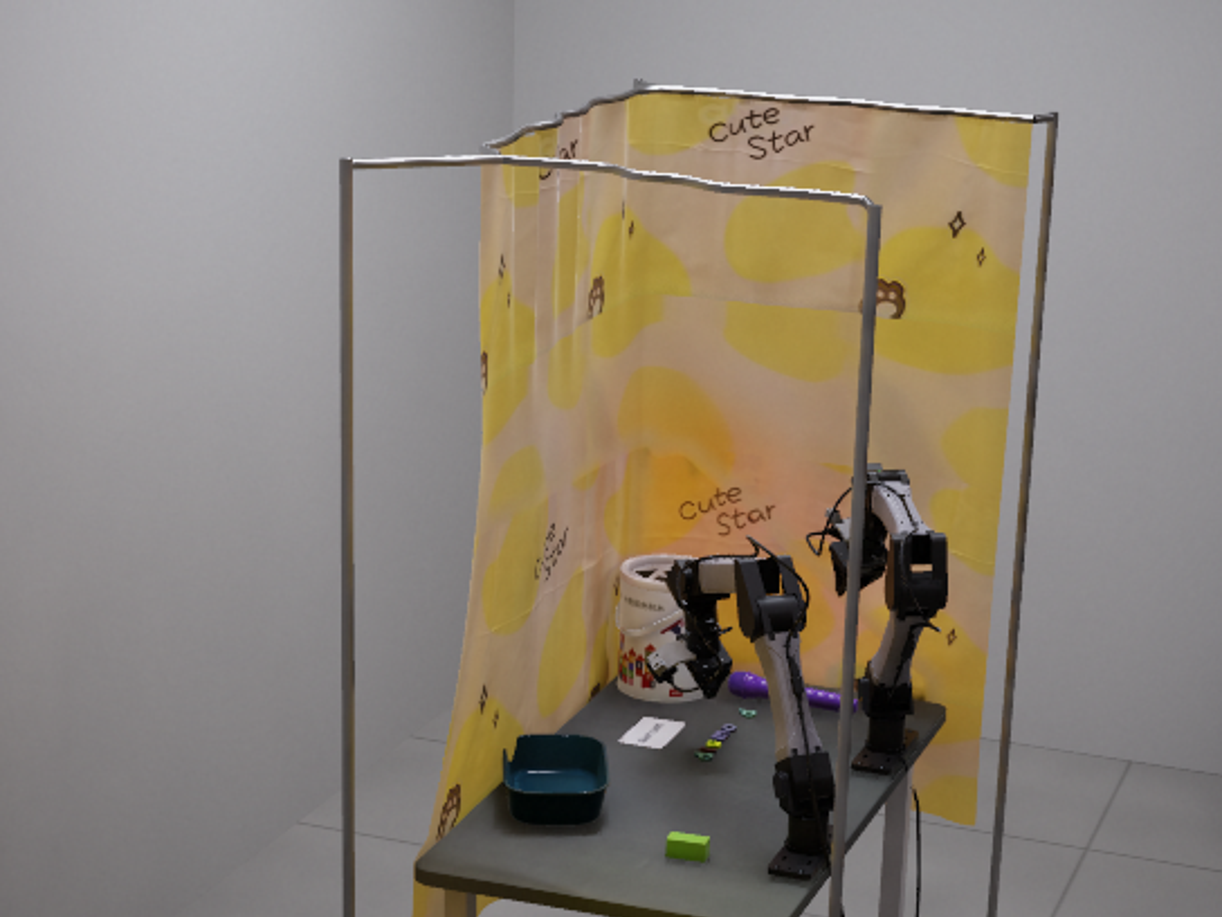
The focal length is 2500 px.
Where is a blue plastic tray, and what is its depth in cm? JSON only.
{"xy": [551, 787], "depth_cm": 408.9}
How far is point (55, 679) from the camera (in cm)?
471.4
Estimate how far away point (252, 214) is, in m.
5.204
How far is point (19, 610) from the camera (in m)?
4.570
